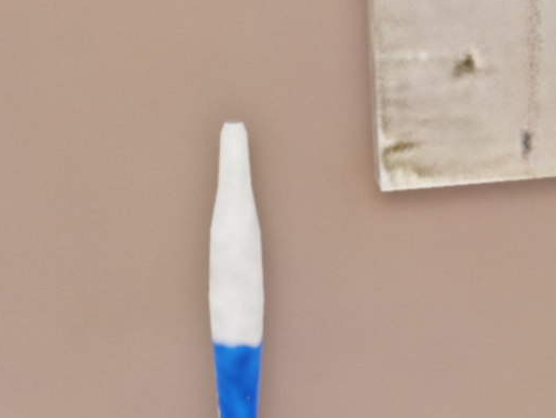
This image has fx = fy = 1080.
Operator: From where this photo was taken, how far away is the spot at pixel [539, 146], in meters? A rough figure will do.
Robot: 0.18m
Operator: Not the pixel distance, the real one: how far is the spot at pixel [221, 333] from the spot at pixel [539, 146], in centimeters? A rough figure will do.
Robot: 6cm
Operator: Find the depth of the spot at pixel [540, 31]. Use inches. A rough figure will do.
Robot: 7in
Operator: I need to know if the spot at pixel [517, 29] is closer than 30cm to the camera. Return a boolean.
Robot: true
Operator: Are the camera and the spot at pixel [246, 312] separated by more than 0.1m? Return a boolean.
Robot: true
